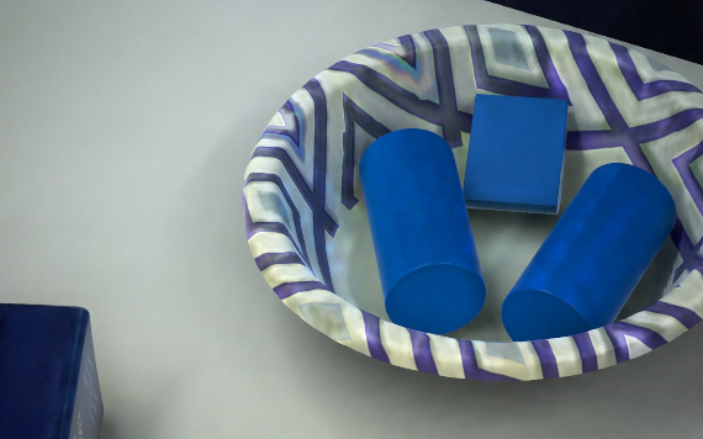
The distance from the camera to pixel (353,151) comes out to 75.2 cm.
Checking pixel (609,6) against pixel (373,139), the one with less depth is pixel (373,139).
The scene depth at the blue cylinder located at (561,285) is 68.9 cm.
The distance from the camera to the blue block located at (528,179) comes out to 74.3 cm.
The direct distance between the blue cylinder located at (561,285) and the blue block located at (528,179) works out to 6.3 cm.
